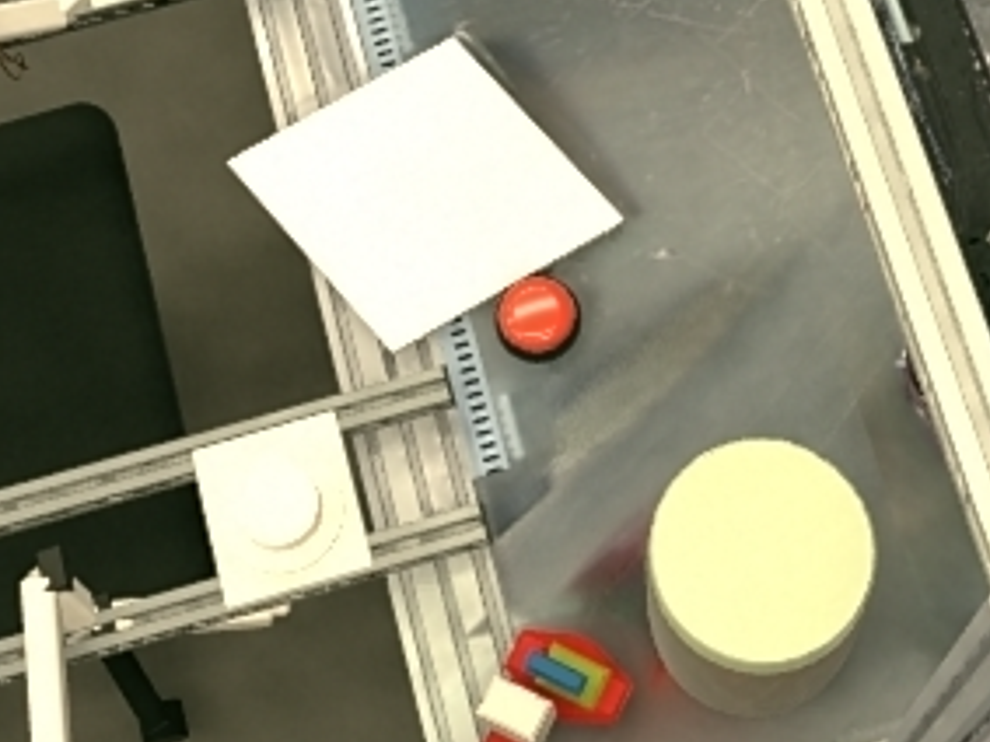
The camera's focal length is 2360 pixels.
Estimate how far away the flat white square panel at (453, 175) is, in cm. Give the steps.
Physical size ≈ 22.4 cm
Edge pixels: (310, 258), (538, 128)
Size in pixels = √((538 - 310)² + (258 - 128)²) = 262 px
Distance from the camera = focal length × physical size / size in pixels = 2360 × 22.4 / 262 = 201.8 cm
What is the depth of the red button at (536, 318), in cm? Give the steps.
Physical size ≈ 7.0 cm
Edge pixels: (536, 277), (536, 363)
Size in pixels = 363 - 277 = 86 px
Distance from the camera = focal length × physical size / size in pixels = 2360 × 7.0 / 86 = 192.1 cm
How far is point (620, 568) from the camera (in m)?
1.891
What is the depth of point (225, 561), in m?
1.872
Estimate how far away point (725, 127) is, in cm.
203.8
